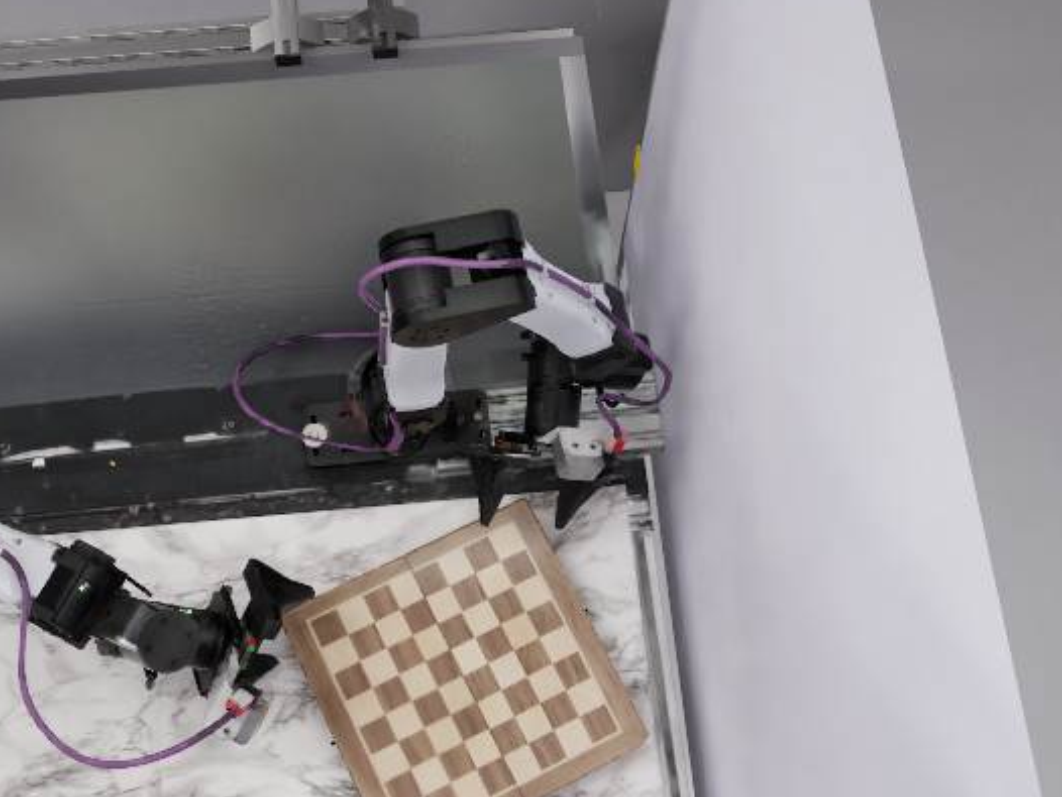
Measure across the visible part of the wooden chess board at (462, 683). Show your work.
Real size ~ 28.8 cm
Endpoints: (337, 745), (589, 621)
Apparent size = sqrt((589 - 337)**2 + (745 - 621)**2) = 281 px
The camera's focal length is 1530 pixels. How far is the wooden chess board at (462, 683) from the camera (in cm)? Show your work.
Distance from the camera = focal length * real size / apparent size = 1530 * 28.8 / 281 = 156.8 cm
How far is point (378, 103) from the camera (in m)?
1.84
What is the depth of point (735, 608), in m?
1.38
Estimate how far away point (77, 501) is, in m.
1.65
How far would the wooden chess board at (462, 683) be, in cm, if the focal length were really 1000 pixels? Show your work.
Distance from the camera = focal length * real size / apparent size = 1000 * 28.8 / 281 = 102.5 cm
